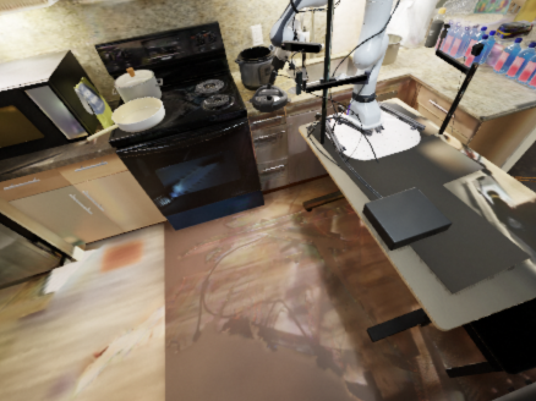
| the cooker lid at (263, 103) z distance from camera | 4.6 ft. |
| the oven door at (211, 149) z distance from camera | 4.9 ft. |
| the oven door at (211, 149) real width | 2.4 ft. |
